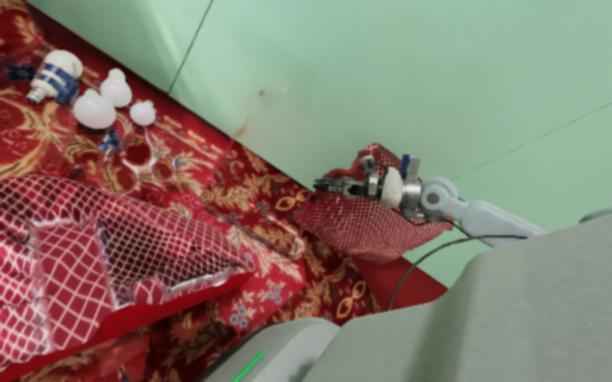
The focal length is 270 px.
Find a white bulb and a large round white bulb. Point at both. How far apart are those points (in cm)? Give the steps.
White bulb: pixel (60, 65), depth ≈ 63.3 cm
Large round white bulb: pixel (105, 112), depth ≈ 64.0 cm
Difference in the image plane ≈ 15.0 cm
Depth difference = 64.0 − 63.3 = 0.7 cm
Total distance = √(difference in the image plane² + depth difference²) = √(15.0² + 0.7²) = 15.0 cm
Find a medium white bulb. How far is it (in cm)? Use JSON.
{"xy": [117, 94], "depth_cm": 69.4}
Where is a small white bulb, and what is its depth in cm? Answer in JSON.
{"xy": [144, 117], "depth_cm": 72.6}
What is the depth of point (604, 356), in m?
0.114
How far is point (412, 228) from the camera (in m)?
0.954
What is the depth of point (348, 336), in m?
0.297
